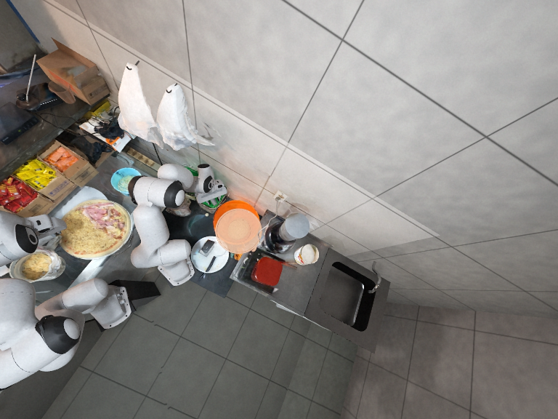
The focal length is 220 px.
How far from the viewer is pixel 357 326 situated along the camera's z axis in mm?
1692

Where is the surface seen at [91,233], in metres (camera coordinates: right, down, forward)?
(-1.080, 0.140, 1.254)

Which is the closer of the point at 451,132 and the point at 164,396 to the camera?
the point at 451,132

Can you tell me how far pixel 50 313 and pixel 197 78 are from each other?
1.03m

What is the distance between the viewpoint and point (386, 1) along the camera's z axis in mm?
460

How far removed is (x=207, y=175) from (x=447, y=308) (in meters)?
2.07

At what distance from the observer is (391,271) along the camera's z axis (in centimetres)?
161.8

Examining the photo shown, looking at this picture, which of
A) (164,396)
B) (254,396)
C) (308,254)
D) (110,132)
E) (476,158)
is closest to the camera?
(476,158)

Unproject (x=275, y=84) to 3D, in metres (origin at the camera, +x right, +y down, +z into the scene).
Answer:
(-0.014, -0.423, 0.739)

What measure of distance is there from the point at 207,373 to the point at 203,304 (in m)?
0.58

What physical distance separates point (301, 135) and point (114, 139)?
112.7 cm

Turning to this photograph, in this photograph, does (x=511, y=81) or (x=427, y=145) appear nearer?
(x=511, y=81)

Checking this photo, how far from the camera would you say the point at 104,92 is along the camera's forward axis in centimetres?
118.0

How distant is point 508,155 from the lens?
60.7cm

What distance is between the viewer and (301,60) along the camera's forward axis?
0.64m

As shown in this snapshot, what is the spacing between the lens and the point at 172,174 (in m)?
0.92

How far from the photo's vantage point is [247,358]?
81.35 inches

